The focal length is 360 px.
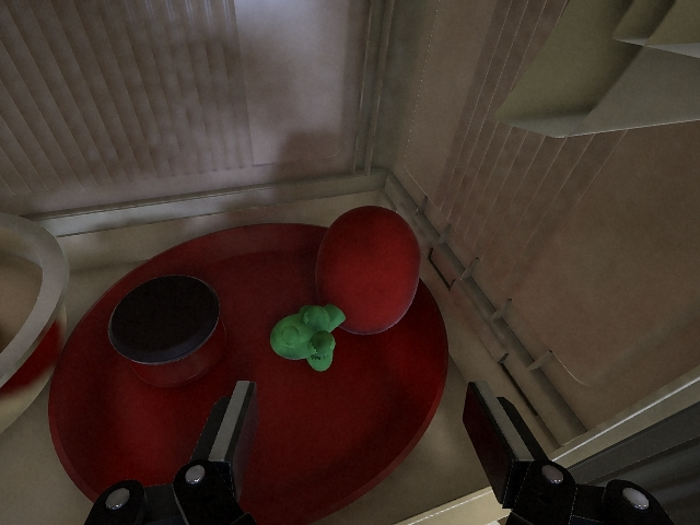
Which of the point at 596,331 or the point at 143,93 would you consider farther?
the point at 143,93

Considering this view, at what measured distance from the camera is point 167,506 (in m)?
0.096

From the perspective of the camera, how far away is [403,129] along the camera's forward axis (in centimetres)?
31.6

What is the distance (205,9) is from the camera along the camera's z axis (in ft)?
0.719

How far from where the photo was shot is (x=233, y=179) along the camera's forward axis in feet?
1.019

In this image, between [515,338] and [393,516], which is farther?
[515,338]

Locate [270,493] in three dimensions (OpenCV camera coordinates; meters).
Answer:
(-0.045, 0.132, 0.201)

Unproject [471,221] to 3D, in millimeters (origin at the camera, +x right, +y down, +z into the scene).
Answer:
(82, -28, 245)

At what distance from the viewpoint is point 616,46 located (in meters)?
0.015

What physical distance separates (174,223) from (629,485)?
1.062ft

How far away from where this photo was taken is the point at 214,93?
25.3 centimetres

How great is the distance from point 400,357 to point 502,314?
0.079 meters

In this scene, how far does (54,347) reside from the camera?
21.4 cm

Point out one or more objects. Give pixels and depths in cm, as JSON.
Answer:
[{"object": "red ovoid", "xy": [385, 270], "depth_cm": 21.7}, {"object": "steel bowl", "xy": [41, 346], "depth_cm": 20.0}]

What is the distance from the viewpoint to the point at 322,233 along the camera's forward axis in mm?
335

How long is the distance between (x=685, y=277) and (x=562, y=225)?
0.053 meters

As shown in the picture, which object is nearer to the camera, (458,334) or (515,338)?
(515,338)

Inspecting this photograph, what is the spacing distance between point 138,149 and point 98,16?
0.085 m
